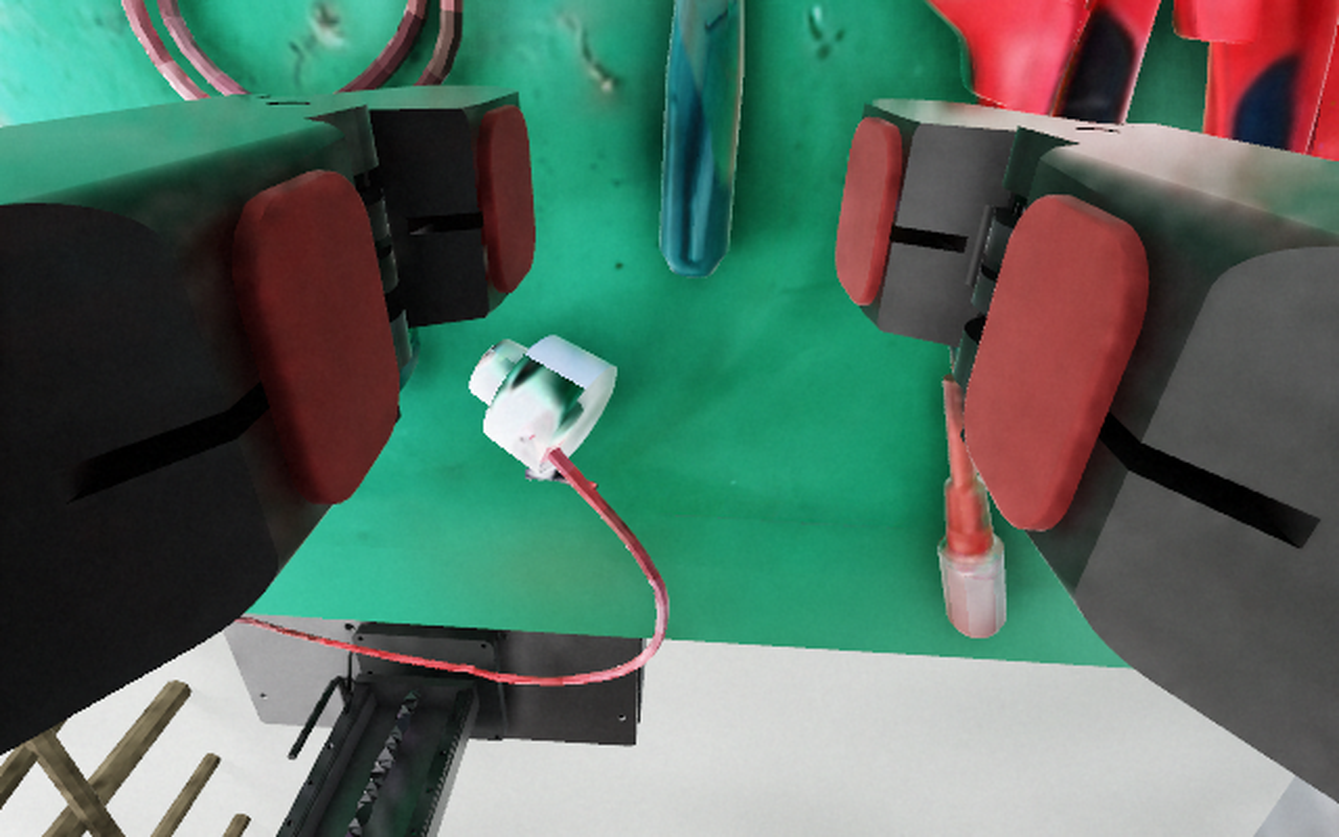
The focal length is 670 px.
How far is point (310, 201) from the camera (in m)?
0.068
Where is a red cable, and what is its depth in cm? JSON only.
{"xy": [568, 471], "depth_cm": 17.9}
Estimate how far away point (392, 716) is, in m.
0.790
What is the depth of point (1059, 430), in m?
0.067
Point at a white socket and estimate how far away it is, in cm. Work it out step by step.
Location: (515, 381)
Endpoints: (473, 376), (591, 430)
Size in the image = √((591 - 473)² + (430 - 376)²) = 130 px
Real size ≈ 3.6 cm
Distance = focal length × real size / size in the image = 670 × 3.6 / 130 = 18.6 cm
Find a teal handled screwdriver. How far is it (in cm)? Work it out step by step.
Location: (708, 74)
Endpoints: (663, 136), (738, 140)
Size in the image = √((738 - 663)² + (140 - 136)²) = 75 px
Real size ≈ 1.8 cm
Distance = focal length × real size / size in the image = 670 × 1.8 / 75 = 16.1 cm
